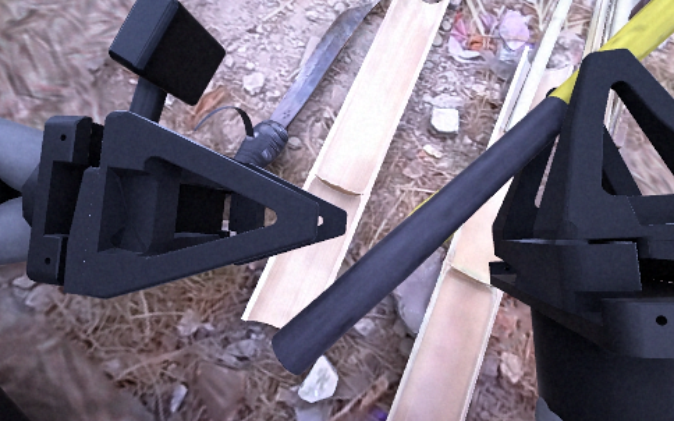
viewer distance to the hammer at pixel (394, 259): 4 inches
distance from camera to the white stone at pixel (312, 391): 11 inches
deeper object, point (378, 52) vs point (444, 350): point (378, 52)
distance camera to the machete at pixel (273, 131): 13 inches
